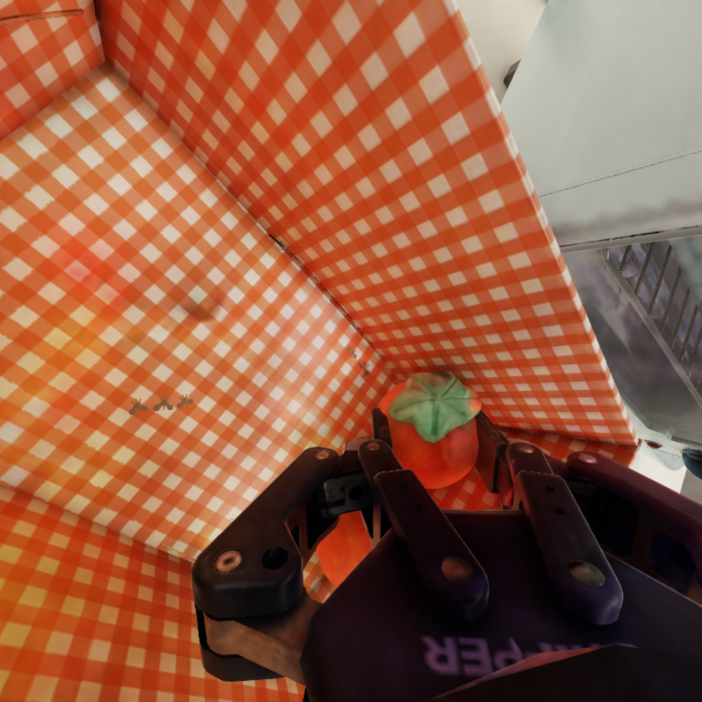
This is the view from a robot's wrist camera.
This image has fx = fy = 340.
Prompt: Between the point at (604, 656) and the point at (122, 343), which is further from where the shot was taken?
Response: The point at (122, 343).

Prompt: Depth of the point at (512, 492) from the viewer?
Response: Approx. 12.1 cm.

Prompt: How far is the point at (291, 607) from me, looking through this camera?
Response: Approx. 7.2 cm.

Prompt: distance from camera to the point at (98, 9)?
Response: Approx. 9.7 cm.

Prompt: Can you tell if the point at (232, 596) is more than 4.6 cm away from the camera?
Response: Yes.

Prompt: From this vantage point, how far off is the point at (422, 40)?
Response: Approx. 7.2 cm.

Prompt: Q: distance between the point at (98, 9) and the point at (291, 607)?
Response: Approx. 16.7 cm.

